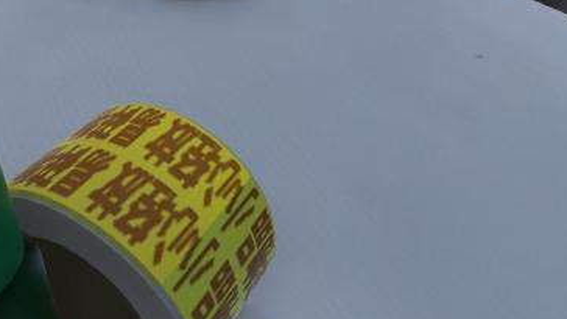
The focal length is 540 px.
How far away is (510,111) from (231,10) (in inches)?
7.73

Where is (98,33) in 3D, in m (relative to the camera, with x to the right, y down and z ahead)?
(-0.118, -0.080, 0.338)

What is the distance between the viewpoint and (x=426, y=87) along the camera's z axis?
0.335 m

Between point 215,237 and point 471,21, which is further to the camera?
point 471,21

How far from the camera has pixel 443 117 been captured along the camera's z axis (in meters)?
0.313

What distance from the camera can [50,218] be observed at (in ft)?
0.424

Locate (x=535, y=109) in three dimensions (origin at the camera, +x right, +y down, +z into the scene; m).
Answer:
(0.150, -0.030, 0.331)

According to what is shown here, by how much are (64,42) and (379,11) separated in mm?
226

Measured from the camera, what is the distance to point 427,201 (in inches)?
10.18

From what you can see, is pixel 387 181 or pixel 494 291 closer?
pixel 494 291

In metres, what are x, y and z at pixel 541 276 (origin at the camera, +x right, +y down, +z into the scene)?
(0.108, 0.049, 0.233)

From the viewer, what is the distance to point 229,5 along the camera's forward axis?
389mm

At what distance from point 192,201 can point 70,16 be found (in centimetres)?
26.2

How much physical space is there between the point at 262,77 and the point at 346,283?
0.151 meters

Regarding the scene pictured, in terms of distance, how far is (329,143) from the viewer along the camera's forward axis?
11.11 inches

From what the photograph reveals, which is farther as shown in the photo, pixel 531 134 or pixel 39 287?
pixel 531 134

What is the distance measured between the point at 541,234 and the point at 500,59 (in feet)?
0.529

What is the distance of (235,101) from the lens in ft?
0.985

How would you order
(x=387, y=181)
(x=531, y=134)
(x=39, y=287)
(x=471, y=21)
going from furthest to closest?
(x=471, y=21), (x=531, y=134), (x=387, y=181), (x=39, y=287)

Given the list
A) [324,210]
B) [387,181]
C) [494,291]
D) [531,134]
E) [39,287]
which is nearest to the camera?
[39,287]

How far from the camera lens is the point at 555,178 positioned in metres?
0.284

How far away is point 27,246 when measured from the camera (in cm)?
13.2
